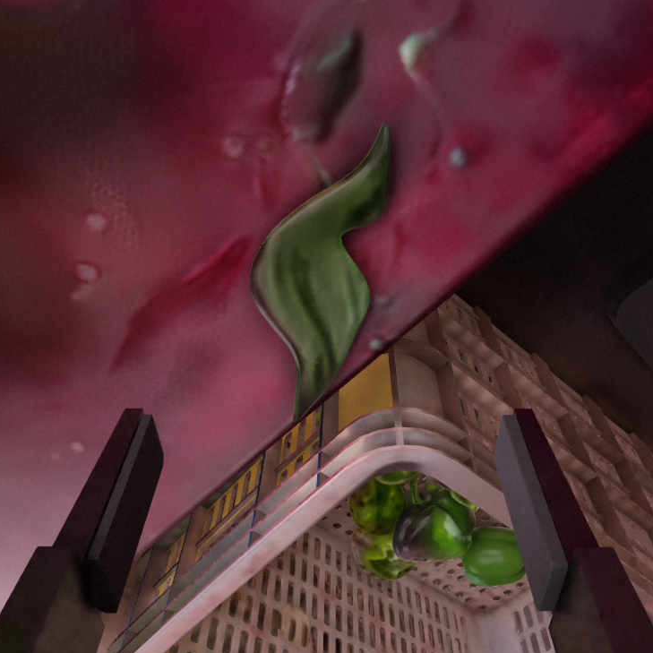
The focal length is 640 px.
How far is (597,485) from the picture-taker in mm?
463

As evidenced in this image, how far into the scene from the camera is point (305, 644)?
0.609 meters

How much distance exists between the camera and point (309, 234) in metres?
0.173

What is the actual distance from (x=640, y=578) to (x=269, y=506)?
0.237m

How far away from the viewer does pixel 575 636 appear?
105 millimetres

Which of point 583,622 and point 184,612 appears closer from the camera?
point 583,622

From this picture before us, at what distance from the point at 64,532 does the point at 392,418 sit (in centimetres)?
24.6

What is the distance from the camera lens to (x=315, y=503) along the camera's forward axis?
33.8cm

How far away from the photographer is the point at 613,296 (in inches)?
22.13

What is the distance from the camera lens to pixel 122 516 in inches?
4.85

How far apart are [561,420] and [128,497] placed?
47.5cm

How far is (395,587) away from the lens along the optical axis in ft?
2.503

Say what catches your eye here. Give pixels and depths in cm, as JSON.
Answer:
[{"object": "green bell pepper", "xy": [438, 524], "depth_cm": 65.7}, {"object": "green leaf", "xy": [325, 305], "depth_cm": 18.4}]

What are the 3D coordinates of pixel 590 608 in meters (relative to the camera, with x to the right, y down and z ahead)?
(0.042, 0.045, 0.099)

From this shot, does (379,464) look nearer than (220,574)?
Yes

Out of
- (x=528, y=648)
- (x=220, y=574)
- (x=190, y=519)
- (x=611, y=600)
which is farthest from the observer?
(x=528, y=648)

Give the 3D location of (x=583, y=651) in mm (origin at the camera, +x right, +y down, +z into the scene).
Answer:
(43, 54, 101)

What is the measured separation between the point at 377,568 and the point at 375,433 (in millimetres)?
468
